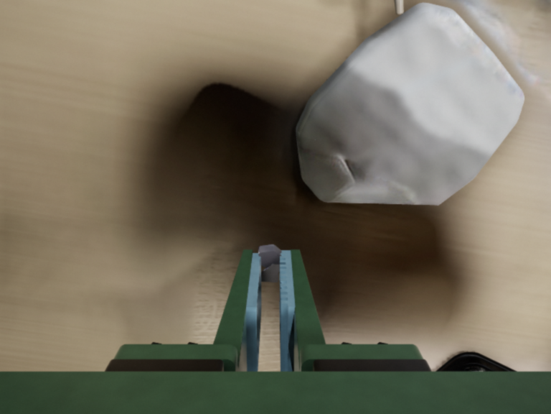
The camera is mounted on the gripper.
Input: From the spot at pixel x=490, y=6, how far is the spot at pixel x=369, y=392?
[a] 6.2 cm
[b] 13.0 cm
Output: [b] 13.0 cm
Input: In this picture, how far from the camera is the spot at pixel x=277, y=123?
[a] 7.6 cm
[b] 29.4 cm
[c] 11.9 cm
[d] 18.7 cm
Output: [d] 18.7 cm
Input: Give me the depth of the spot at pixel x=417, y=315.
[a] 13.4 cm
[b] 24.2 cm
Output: [b] 24.2 cm
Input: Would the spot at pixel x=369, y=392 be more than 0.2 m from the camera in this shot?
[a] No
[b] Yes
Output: [a] No
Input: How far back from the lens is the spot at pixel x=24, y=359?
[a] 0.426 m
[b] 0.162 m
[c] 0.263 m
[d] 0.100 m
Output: [c] 0.263 m
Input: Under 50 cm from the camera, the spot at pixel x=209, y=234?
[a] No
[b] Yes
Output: [b] Yes
